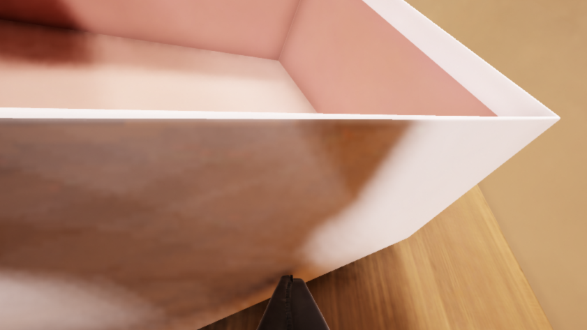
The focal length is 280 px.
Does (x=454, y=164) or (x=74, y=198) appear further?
(x=454, y=164)

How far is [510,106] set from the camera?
0.390ft

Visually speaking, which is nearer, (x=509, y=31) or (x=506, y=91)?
(x=506, y=91)

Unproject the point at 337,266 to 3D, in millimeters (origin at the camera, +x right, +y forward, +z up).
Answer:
(21, 129, -47)

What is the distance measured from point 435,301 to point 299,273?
10.4 centimetres

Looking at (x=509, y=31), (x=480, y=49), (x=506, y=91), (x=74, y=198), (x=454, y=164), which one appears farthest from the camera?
(x=480, y=49)

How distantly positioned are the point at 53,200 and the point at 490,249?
257mm

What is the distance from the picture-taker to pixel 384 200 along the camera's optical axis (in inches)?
3.09

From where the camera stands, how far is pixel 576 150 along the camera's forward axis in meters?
0.20

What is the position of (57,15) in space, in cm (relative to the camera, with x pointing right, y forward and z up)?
(-13.3, 17.0, 8.4)

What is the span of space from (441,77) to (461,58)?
12 millimetres

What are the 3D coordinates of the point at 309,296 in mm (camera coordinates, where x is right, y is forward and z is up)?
(5, 77, -36)

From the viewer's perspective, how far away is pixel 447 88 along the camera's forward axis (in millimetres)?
140

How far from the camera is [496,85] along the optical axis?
4.82 inches

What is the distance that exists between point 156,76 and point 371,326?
0.18 metres

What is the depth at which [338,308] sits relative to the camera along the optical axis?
5.27 inches

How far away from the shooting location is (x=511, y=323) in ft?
0.55

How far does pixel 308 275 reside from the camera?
4.49 inches

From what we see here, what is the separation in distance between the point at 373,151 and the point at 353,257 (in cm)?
9.3

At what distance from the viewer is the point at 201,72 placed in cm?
20.0

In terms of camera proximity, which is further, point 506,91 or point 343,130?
point 506,91

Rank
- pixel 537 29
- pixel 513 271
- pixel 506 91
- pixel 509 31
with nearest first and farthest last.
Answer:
pixel 506 91
pixel 513 271
pixel 537 29
pixel 509 31

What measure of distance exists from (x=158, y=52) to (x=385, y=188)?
18.7 centimetres
